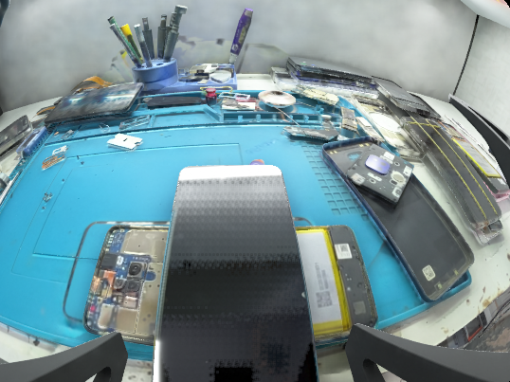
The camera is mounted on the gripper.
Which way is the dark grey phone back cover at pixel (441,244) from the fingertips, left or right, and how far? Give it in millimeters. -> Right 170 millimeters.
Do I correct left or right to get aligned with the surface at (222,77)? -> Left.
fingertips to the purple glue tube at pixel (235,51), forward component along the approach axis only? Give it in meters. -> Around 0.27 meters.
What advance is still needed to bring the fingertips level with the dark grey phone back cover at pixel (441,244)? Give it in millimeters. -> Around 63 millimeters.
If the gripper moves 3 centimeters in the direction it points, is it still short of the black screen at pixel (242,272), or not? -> Yes.
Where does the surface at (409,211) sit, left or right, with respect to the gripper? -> Right.
